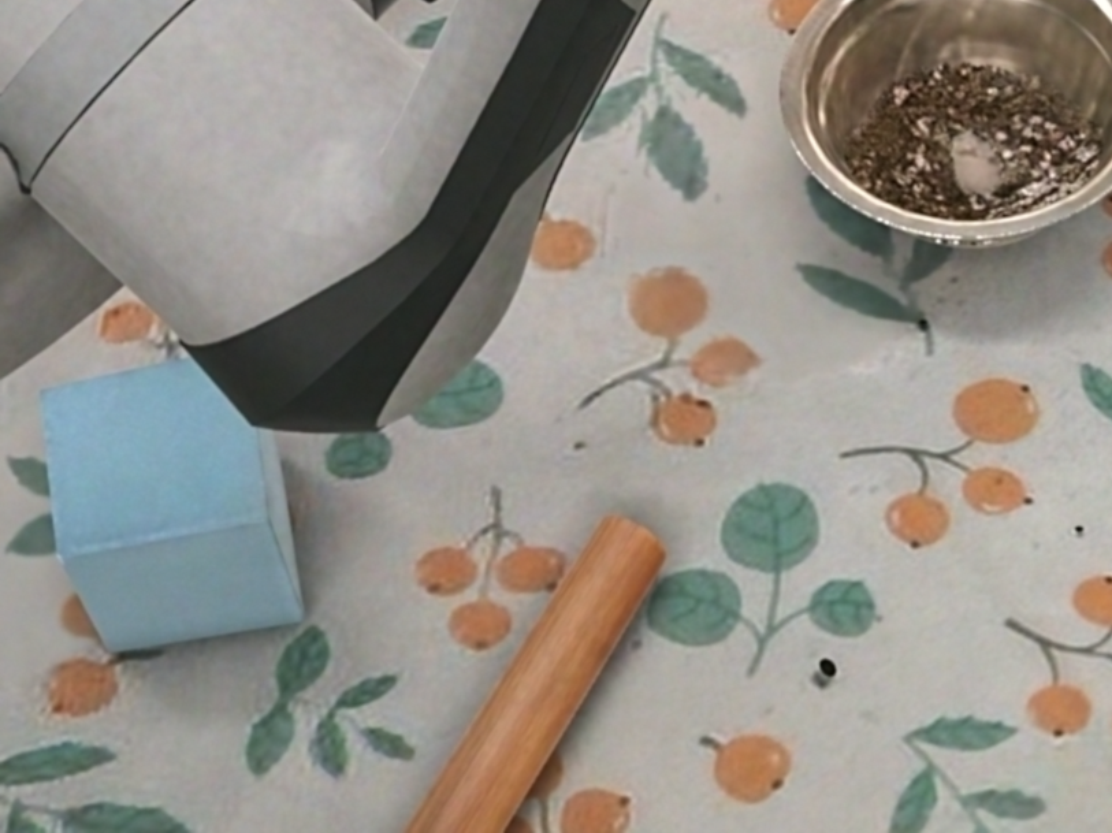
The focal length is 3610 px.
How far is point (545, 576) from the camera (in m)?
1.219
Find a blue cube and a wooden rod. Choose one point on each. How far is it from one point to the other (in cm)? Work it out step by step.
Blue cube: pixel (121, 482), depth ≈ 117.2 cm
Wooden rod: pixel (499, 762), depth ≈ 114.7 cm
Gap in the image plane ≈ 15.2 cm
Depth gap = 117.2 − 114.7 = 2.5 cm
Straight-line distance = √(gap in the image plane² + depth gap²) = √(15.2² + 2.5²) = 15.4 cm
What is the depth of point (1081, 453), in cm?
123.2
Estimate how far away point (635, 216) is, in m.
1.309
